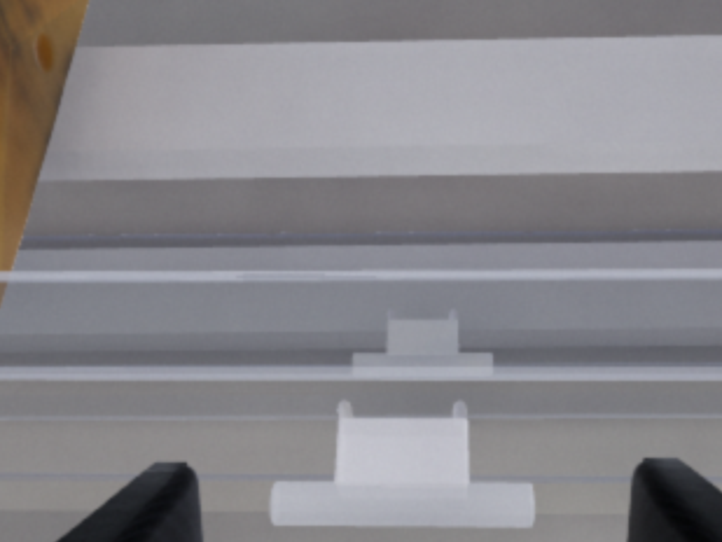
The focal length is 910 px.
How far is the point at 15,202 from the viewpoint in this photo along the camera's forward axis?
0.146 metres

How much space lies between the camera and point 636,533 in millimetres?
108

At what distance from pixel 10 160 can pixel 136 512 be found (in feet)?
0.234

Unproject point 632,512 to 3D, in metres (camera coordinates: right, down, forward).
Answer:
(0.034, 0.030, 0.111)

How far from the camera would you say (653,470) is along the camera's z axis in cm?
10.5

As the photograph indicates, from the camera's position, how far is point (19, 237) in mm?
147

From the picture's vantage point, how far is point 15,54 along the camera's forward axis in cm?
14.7

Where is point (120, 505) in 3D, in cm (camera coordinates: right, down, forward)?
(-2.6, 2.5, 9.9)

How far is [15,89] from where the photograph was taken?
0.147 meters

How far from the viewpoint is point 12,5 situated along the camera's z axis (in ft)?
0.482

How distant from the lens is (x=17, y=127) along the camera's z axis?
0.484 feet

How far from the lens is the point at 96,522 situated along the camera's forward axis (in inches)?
3.74

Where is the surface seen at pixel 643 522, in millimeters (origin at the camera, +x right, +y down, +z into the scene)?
(33, 29, 104)

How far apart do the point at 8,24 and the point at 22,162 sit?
0.021 m
